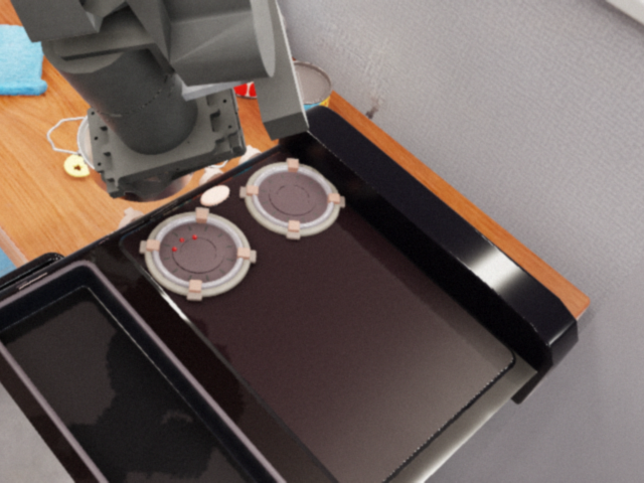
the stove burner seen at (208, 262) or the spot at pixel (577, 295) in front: stove burner seen at (208, 262)
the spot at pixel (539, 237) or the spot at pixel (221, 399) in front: spot at pixel (221, 399)
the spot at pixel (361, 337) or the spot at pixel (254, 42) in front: spot at pixel (254, 42)
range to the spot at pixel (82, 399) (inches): 22.6
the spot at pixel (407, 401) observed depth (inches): 23.3
